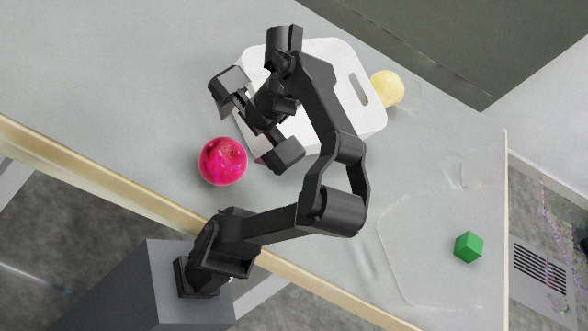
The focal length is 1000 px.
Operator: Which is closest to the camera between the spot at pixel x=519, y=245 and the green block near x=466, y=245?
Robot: The green block near x=466, y=245.
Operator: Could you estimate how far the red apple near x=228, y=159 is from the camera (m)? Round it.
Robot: 1.6 meters.
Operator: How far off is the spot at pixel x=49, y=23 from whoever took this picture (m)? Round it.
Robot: 1.7 meters.
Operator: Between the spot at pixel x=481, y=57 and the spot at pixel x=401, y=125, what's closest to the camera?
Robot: The spot at pixel x=401, y=125.
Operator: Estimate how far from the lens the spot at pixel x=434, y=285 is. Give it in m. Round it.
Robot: 1.9 meters.
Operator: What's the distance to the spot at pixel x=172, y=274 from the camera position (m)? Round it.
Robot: 1.6 meters.
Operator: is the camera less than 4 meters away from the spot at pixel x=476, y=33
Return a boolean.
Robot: True
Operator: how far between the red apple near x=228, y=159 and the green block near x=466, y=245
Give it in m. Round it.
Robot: 0.6 meters.
